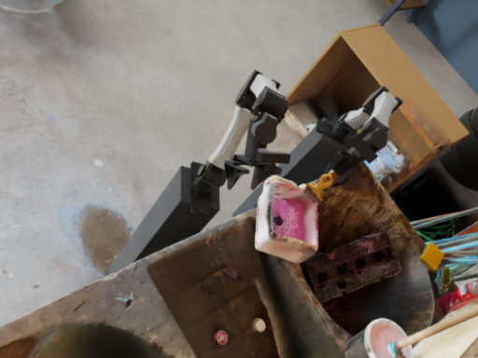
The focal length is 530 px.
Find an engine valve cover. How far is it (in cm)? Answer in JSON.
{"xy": [330, 290], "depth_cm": 200.1}
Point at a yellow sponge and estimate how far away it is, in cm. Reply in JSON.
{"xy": [432, 259], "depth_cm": 209.7}
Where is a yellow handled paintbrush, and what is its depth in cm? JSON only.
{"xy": [309, 191], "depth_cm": 173.2}
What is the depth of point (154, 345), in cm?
141.2
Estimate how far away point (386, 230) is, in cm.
219.3
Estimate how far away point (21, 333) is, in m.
1.272
